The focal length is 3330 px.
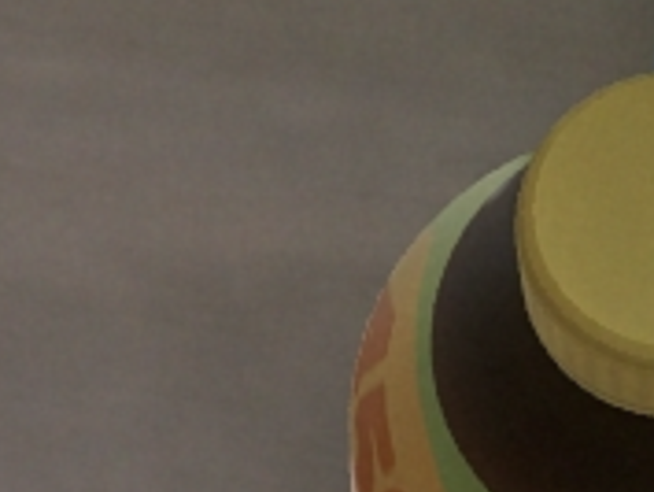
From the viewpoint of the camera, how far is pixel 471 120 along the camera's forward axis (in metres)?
0.518

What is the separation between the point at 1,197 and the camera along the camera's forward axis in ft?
1.701

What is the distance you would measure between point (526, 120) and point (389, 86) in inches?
0.87

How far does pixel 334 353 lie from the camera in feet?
1.655

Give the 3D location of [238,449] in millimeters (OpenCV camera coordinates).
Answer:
(-13, 31, 500)

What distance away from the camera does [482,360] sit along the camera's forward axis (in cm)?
33.3

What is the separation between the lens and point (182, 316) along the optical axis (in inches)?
20.02

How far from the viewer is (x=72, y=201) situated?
1.698 ft

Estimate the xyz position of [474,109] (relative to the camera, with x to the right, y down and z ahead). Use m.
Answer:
(0.023, -0.021, 0.519)

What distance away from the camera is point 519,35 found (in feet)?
1.717

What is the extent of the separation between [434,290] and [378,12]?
0.185m

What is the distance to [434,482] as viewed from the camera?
0.344 meters

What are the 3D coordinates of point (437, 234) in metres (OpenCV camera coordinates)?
(0.012, -0.001, 0.359)

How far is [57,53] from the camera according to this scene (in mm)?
528
